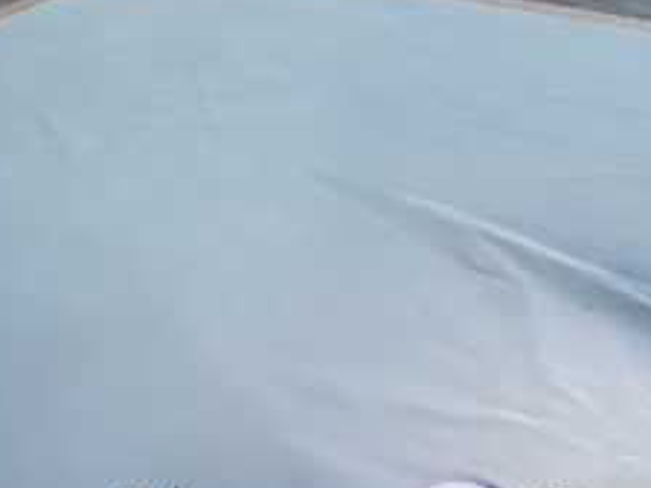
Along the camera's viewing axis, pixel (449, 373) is 0.235 m out.
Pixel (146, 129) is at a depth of 0.403 m.
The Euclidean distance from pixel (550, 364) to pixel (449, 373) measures 0.043 m.
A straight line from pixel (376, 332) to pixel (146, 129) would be 0.220 m long.
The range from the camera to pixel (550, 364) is 0.239 m.
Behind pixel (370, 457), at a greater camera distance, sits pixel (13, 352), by 0.042 m.
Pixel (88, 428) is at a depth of 0.213 m.
